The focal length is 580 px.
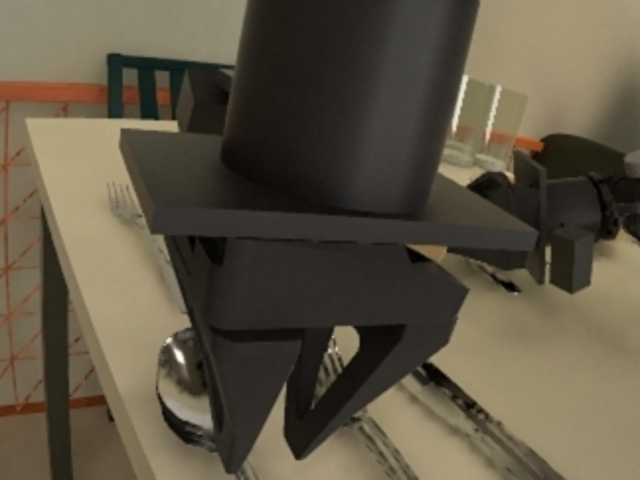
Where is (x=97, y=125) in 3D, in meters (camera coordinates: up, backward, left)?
(0.156, -0.716, 0.292)

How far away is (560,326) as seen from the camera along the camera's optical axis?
436mm

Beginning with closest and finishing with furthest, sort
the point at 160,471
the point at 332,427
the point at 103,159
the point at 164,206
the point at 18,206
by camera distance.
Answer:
the point at 164,206
the point at 332,427
the point at 160,471
the point at 103,159
the point at 18,206

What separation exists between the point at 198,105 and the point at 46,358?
728 millimetres

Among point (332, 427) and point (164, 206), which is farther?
point (332, 427)

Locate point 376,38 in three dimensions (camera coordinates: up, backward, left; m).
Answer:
(0.042, -0.114, -0.012)

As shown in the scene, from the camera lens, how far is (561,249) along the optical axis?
39.2 cm

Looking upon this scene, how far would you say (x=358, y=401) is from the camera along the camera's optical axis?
0.166 meters

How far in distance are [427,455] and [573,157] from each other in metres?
1.519

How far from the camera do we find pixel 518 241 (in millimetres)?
148

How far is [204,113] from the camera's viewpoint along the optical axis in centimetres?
20.9

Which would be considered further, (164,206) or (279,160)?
(279,160)

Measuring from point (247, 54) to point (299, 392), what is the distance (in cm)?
11.5

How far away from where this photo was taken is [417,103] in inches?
4.83

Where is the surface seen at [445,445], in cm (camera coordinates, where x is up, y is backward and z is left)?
(-10.2, -27.1, -6.4)

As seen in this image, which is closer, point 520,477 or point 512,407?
point 520,477

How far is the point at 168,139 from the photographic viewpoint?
0.154m

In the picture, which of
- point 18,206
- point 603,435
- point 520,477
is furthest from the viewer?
point 18,206

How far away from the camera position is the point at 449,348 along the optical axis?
1.195 ft

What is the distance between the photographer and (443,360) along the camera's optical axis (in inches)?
13.73

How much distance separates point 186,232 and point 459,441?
0.722 ft

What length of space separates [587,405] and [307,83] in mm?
309

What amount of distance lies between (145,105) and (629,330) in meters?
0.841
